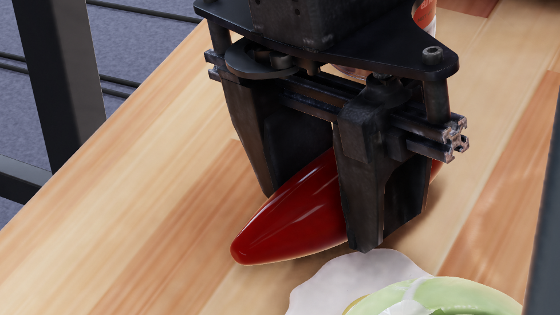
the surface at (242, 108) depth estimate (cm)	33.2
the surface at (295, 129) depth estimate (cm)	33.9
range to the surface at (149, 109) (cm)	40.1
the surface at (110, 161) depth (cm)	38.0
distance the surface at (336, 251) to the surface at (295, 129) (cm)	4.1
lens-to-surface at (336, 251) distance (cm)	34.4
